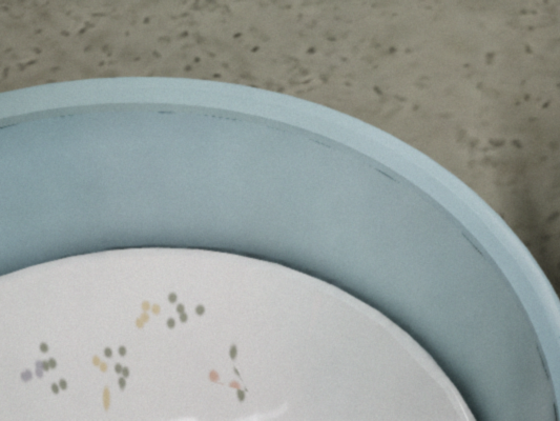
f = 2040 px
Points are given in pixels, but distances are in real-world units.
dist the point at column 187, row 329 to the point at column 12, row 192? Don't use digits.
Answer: fifty-five millimetres
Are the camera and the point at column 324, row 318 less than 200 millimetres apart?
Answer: no
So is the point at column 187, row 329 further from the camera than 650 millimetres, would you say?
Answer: no
